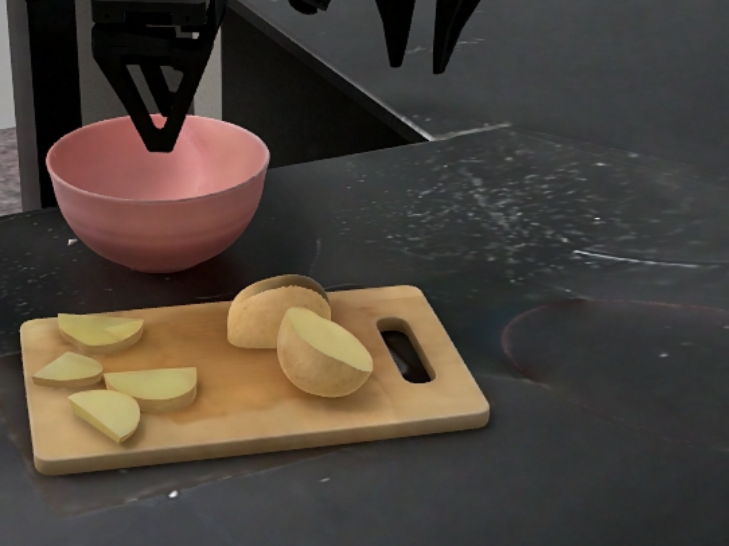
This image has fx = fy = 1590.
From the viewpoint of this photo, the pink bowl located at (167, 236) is 1021 millimeters away.
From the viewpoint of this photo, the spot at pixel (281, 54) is 1872 millimeters away.
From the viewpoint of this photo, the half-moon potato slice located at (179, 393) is 907 millimeters away.
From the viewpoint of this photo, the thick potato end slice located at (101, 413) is 880 millimeters away.
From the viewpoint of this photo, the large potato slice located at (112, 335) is 966 millimeters away.
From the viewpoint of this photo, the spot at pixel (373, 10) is 1594 millimeters away.
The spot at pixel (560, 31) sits 1548 millimeters from the camera.
